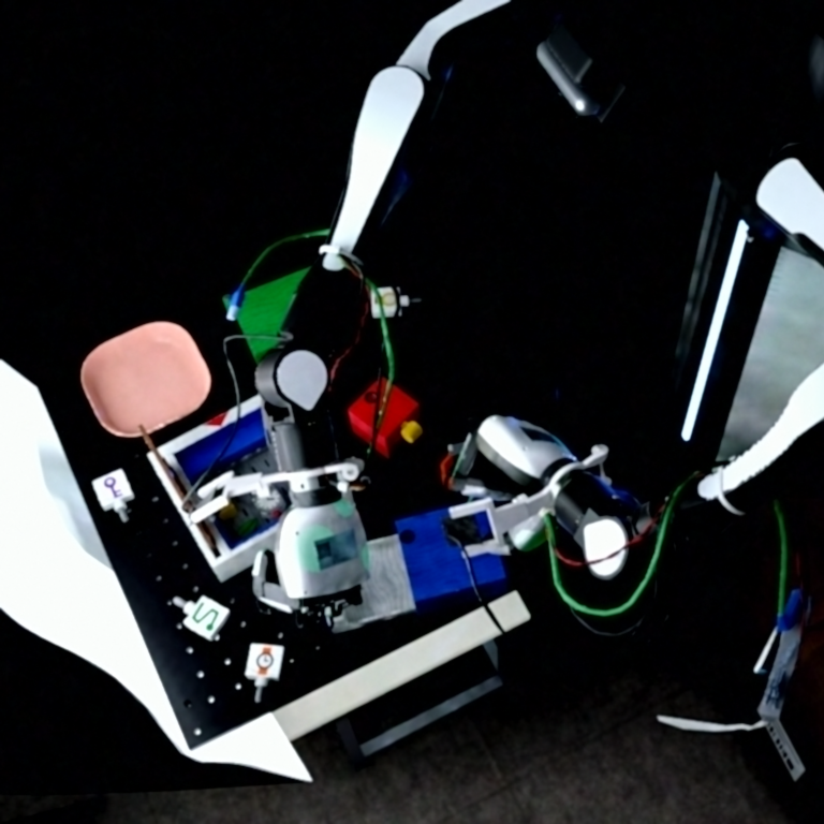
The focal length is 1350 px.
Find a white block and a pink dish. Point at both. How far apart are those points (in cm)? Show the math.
White block: at (119, 490), depth ≈ 149.1 cm
Pink dish: at (147, 387), depth ≈ 156.3 cm
Gap in the image plane ≈ 11.6 cm
Depth gap = 156.3 − 149.1 = 7.2 cm
Straight-line distance = √(gap in the image plane² + depth gap²) = √(11.6² + 7.2²) = 13.7 cm
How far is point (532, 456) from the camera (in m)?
1.28
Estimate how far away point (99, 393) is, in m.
1.55
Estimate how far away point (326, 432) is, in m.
1.28
